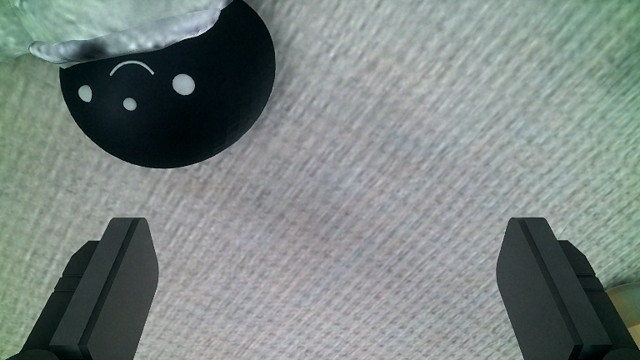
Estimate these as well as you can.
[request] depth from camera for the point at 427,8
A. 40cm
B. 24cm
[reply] B. 24cm
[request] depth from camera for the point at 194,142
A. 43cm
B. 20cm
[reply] B. 20cm
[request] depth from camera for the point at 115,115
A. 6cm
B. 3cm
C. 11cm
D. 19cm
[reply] D. 19cm
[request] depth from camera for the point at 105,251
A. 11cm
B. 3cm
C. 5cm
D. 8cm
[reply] A. 11cm
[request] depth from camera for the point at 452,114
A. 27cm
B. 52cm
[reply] A. 27cm
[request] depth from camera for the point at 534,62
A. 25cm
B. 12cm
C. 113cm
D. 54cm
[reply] A. 25cm
